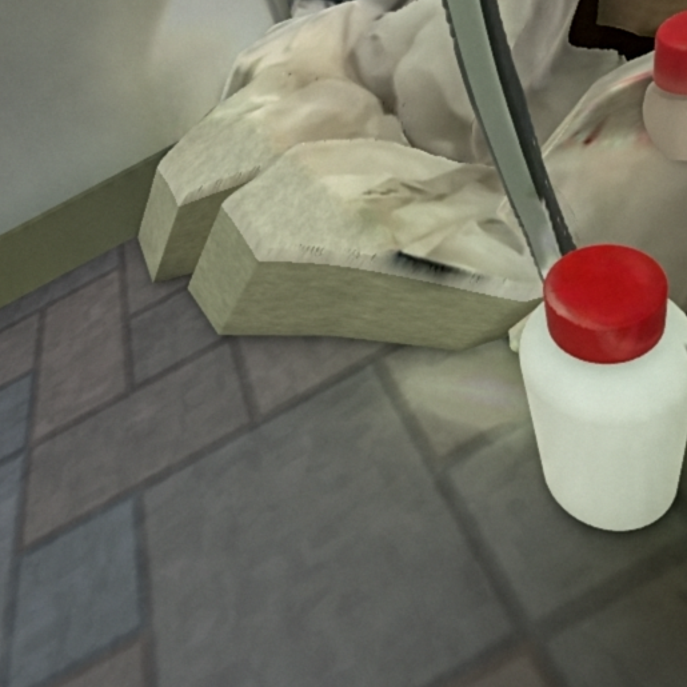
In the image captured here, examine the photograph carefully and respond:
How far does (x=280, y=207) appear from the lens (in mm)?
397

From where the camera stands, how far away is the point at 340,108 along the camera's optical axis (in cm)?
42.8

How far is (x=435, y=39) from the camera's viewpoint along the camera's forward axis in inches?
16.39

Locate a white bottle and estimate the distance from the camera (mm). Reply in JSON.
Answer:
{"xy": [635, 472], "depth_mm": 253}

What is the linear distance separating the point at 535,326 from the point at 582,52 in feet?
1.248

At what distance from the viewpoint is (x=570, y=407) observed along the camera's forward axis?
0.226 meters

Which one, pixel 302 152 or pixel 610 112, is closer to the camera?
pixel 610 112

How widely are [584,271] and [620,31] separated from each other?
1.514 feet

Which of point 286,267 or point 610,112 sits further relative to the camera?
point 286,267

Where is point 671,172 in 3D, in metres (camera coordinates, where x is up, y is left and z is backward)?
(0.093, -0.176, -0.277)

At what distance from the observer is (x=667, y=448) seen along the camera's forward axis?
0.243 metres

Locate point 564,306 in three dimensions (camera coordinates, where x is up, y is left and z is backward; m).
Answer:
(0.016, -0.087, -0.208)

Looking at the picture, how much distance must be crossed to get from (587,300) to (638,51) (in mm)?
470

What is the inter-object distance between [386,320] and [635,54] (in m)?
0.397

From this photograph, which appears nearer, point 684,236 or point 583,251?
point 583,251

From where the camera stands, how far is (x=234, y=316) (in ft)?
1.613

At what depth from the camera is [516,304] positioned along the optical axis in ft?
1.149

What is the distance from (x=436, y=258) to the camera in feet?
1.170
